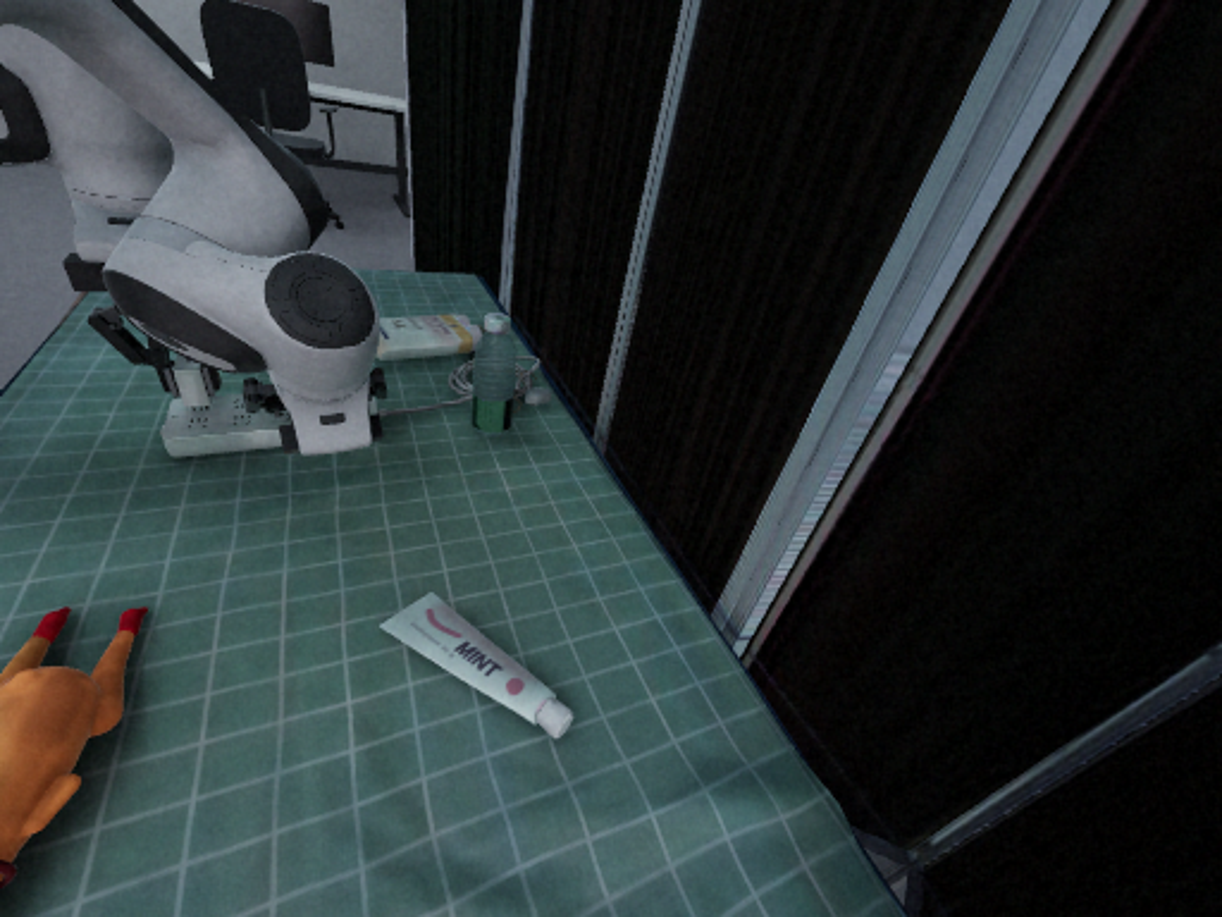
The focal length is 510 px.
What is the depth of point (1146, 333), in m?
0.43
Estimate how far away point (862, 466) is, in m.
0.56
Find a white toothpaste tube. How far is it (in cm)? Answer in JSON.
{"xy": [509, 679], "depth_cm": 42.3}
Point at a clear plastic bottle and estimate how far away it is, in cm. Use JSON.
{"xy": [497, 357], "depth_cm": 66.7}
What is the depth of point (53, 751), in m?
0.31
